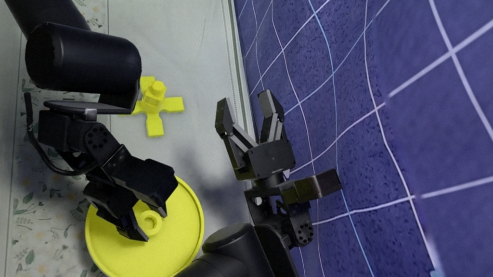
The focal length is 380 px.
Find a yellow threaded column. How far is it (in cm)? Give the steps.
Pixel: (150, 102)
Endpoints: (143, 94), (164, 99)
Span in the image = √((164 - 143)² + (99 - 94)²) = 22 px
Physical span ≈ 4.0 cm
Distance from the camera = focal length · physical span / span in the image = 380 · 4.0 / 22 = 69.1 cm
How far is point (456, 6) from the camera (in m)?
0.324
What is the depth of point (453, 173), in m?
0.362
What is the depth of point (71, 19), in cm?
46.2
